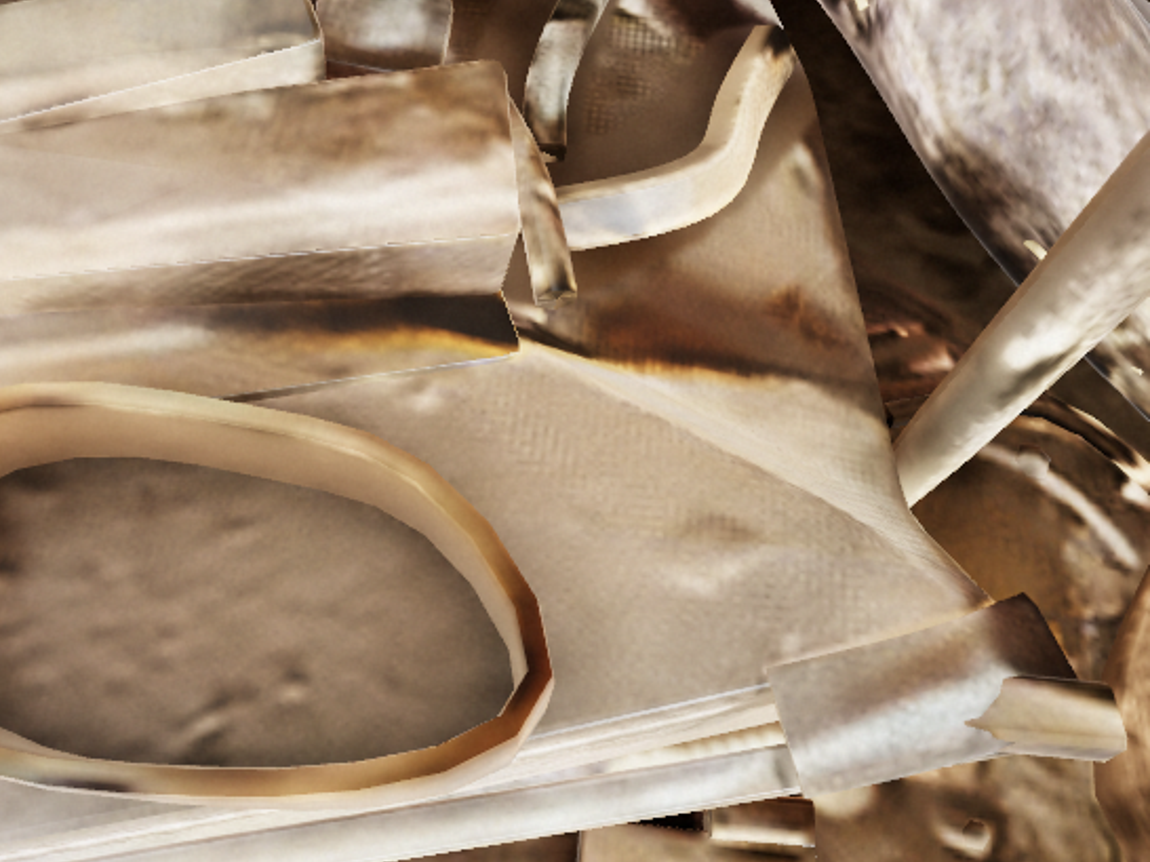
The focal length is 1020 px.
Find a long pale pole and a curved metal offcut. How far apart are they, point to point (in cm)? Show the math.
Long pale pole: at (1100, 260), depth ≈ 15.5 cm
Curved metal offcut: at (611, 213), depth ≈ 20.7 cm
Gap across the image ≈ 6.9 cm
Depth gap = 20.7 - 15.5 = 5.2 cm
Distance = √(gap across the image² + depth gap²) = √(6.9² + 5.2²) = 8.6 cm
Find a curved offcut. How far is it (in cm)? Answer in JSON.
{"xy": [554, 51], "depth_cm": 23.4}
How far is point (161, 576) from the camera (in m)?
0.181
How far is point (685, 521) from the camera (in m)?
0.187
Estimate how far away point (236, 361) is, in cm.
19.7
